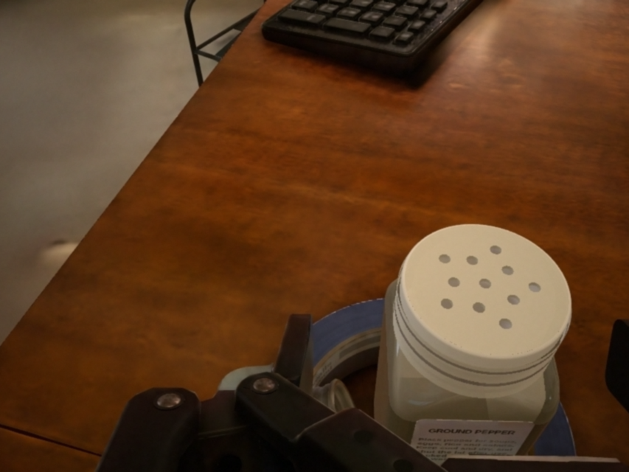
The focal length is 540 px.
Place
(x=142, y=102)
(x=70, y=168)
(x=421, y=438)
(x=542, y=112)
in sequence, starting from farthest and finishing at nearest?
(x=142, y=102) → (x=70, y=168) → (x=542, y=112) → (x=421, y=438)

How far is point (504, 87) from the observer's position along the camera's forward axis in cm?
36.5

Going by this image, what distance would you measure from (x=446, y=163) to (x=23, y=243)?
1.312m

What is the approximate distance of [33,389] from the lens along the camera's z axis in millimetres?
228

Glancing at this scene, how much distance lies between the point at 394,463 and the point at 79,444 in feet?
0.566

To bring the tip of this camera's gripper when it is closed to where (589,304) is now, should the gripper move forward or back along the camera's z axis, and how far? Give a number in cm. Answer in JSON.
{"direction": "forward", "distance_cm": 7.7}

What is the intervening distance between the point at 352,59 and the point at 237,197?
149mm

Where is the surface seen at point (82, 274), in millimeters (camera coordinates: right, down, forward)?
(-114, 19, 268)

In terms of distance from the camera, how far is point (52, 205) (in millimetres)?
1442

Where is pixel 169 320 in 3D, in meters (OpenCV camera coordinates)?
(-0.066, 0.039, 0.248)

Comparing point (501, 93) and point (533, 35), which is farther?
point (533, 35)

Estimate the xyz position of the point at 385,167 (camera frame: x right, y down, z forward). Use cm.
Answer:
(4.1, -4.0, 31.4)

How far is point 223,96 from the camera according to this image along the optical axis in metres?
0.368

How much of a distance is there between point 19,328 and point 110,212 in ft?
0.250

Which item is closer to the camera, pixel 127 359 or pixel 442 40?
pixel 127 359

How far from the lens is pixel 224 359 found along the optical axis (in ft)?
0.767

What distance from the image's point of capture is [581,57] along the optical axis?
38.7 cm

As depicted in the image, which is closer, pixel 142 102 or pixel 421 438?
pixel 421 438

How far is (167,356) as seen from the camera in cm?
23.6

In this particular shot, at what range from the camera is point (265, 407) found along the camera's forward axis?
10.4cm

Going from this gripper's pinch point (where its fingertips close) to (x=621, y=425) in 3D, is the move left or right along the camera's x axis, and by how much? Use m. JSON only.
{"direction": "right", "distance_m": 0.077}

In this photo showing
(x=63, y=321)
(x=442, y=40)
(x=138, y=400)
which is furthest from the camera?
(x=442, y=40)

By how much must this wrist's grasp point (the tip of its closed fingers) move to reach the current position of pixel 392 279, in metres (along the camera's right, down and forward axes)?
(-0.005, -0.008, 0.091)

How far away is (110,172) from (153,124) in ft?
0.759

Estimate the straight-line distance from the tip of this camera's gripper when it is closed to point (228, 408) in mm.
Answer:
82

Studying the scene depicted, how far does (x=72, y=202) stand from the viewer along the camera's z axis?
1447 mm

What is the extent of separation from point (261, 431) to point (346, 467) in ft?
0.082
